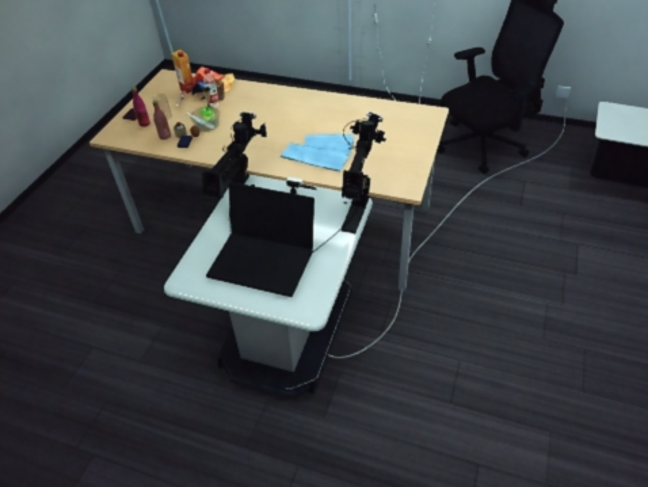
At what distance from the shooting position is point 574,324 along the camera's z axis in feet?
9.82

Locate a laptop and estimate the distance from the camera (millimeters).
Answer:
[281, 232], 2445 millimeters

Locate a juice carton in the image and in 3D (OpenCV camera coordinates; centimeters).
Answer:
(180, 73), at (-82.5, -97.7, 330.7)

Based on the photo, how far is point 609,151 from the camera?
359.8cm

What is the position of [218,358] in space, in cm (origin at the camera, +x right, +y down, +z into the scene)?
(-52.0, 57.0, 284.6)

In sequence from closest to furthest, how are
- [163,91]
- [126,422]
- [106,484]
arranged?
[106,484]
[126,422]
[163,91]

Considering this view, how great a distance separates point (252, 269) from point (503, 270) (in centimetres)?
159.4

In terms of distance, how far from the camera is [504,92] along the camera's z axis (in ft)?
12.61

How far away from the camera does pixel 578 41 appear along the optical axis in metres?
3.79

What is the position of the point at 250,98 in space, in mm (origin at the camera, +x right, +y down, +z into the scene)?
(-429, -842, 3328)

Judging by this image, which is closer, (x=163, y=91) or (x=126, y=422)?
(x=126, y=422)

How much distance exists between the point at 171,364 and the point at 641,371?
7.633ft

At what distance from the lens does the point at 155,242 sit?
3549 mm

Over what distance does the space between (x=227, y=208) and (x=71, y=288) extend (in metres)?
1.26

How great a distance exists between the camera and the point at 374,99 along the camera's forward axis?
3263mm

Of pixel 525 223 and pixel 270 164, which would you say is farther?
pixel 525 223

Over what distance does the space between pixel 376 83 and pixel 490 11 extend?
1.02 m

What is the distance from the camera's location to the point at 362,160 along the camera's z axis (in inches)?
93.31

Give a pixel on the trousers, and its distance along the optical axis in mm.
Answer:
(320, 149), 2936 mm

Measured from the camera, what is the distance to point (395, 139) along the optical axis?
299.5 centimetres
